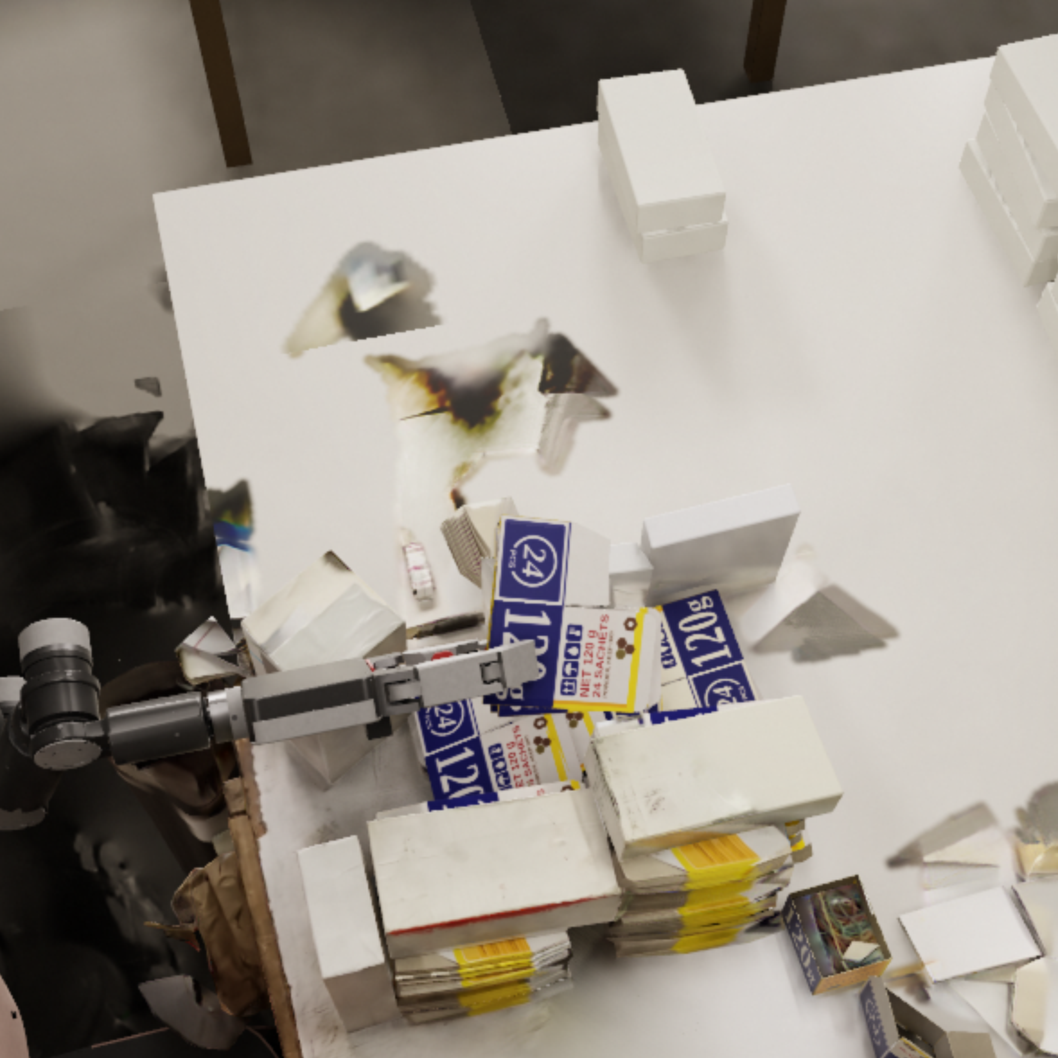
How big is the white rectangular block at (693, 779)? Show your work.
Real span ~ 23.8 cm
Edges: (596, 801), (826, 749)
Span in the image = sqrt((826 - 596)**2 + (801 - 749)**2) = 236 px
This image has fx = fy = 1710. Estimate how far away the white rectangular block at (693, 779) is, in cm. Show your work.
Distance from the camera = focal length * real span / span in the image = 1710 * 23.8 / 236 = 172.4 cm
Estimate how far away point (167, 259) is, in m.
2.263
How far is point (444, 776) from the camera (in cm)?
189.4
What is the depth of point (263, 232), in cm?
229.6
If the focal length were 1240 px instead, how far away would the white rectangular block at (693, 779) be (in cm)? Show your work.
Distance from the camera = focal length * real span / span in the image = 1240 * 23.8 / 236 = 125.1 cm
